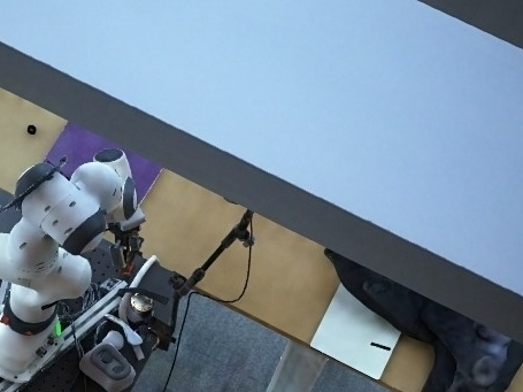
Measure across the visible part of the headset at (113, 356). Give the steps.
Physical span ≈ 12.0 cm
Opposite edges: (95, 380), (124, 343)
Span in pixels = √((124 - 95)² + (380 - 343)²) = 47 px
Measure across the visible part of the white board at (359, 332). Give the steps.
Physical span ≈ 19.9 cm
Opposite edges: (324, 315), (393, 349)
Span in pixels = √((393 - 324)² + (349 - 315)²) = 77 px
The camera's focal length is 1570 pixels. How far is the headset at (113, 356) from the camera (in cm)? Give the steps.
Distance from the camera = focal length · physical span / span in pixels = 1570 · 12.0 / 47 = 400.9 cm
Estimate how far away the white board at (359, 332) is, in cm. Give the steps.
Distance from the camera = focal length · physical span / span in pixels = 1570 · 19.9 / 77 = 405.8 cm
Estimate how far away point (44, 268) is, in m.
3.397
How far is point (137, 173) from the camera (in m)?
4.310
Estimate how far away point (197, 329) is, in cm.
492.9
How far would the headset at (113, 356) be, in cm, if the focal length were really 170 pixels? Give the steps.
Distance from the camera = focal length · physical span / span in pixels = 170 · 12.0 / 47 = 43.4 cm
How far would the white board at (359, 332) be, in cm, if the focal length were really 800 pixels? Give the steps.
Distance from the camera = focal length · physical span / span in pixels = 800 · 19.9 / 77 = 206.8 cm
